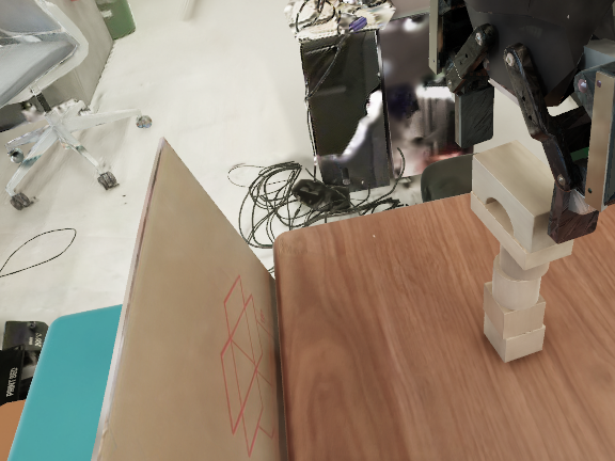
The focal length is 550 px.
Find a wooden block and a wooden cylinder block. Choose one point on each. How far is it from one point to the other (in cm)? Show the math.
Wooden block: pixel (524, 322), depth ≈ 37.2 cm
Wooden cylinder block: pixel (525, 292), depth ≈ 34.8 cm
Offset across the image ≈ 2.6 cm
Depth offset = 37.2 − 34.8 = 2.4 cm
Distance = √(offset across the image² + depth offset²) = √(2.6² + 2.4²) = 3.5 cm
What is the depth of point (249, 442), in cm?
38.9
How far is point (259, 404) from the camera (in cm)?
42.7
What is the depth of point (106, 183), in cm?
205.6
